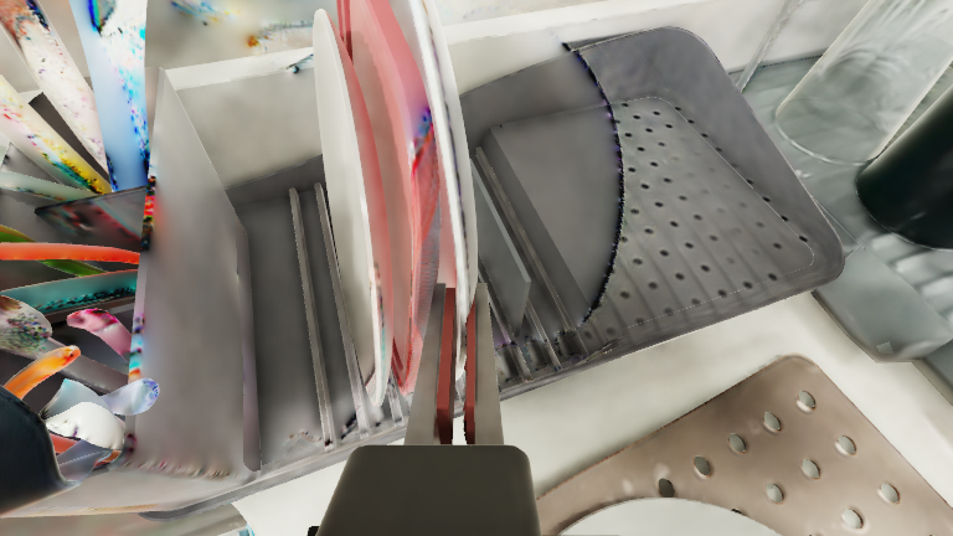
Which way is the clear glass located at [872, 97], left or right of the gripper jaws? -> Right, as far as I can tell.
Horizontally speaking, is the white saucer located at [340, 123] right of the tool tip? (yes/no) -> no
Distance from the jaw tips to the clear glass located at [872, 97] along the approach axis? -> 0.225m in the pointing direction.
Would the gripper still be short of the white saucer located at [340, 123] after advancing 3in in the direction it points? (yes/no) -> yes
